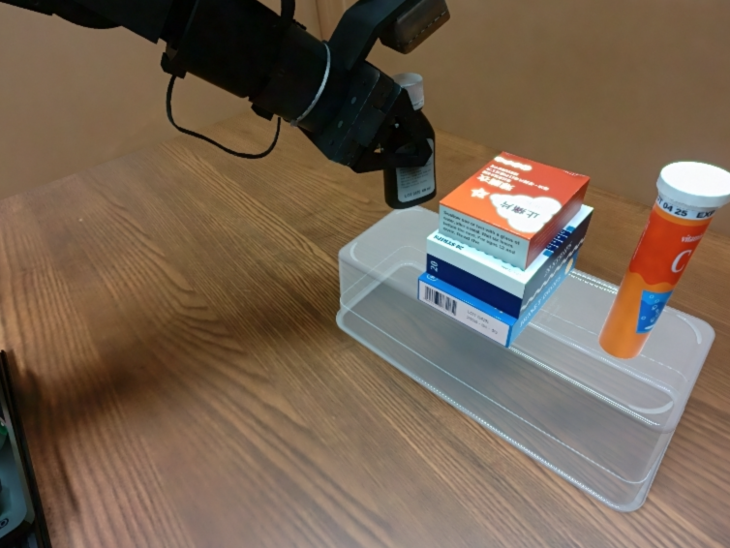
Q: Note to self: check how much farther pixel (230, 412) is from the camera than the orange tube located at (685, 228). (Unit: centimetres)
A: 18.3 centimeters
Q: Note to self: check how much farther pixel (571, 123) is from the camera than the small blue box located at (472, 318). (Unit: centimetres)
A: 29.8 centimeters
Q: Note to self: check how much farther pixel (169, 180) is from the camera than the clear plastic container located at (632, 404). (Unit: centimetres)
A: 48.1 centimeters
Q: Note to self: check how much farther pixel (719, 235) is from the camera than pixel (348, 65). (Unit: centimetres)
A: 24.4 centimeters
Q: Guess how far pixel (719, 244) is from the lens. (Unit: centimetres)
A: 53.4 centimeters
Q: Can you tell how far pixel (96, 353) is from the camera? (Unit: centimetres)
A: 48.5 centimeters
